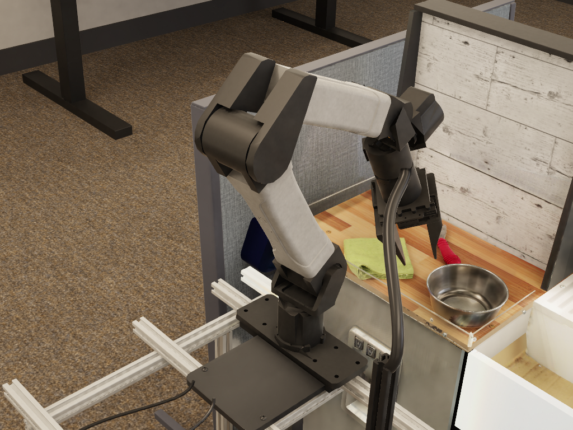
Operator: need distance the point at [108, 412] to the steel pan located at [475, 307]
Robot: 2.9 ft
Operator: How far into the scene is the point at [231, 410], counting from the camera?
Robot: 3.4 ft
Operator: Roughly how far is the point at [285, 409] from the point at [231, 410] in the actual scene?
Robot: 0.2 ft
